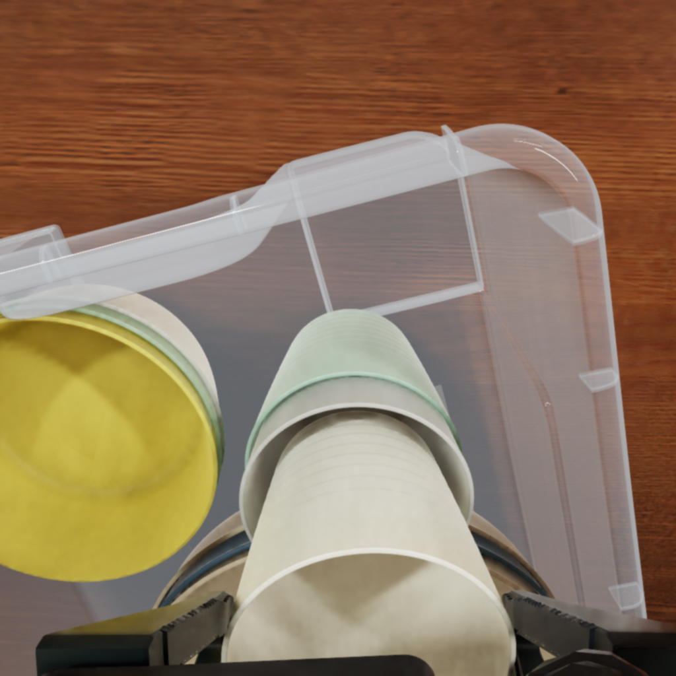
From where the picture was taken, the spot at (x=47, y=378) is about 12.5 inches away.
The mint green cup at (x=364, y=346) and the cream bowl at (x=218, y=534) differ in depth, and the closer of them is the mint green cup.
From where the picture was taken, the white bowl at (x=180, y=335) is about 11.8 inches away.
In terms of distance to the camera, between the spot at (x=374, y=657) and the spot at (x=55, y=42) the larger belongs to the spot at (x=55, y=42).
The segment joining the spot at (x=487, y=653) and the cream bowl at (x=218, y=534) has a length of 6.1 inches.
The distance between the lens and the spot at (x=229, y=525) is 13.1 inches.
